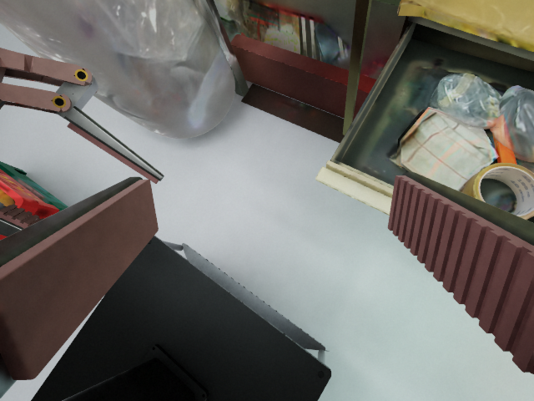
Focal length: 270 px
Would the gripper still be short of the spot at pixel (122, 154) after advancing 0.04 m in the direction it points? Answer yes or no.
yes
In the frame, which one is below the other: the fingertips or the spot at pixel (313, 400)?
the spot at pixel (313, 400)
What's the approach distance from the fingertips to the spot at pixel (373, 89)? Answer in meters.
approx. 0.403 m
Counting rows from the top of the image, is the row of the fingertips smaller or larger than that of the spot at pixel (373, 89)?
larger
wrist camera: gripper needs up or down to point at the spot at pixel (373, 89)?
up
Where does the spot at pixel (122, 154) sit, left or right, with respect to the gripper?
left
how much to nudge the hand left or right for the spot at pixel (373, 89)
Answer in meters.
0.181 m to the right
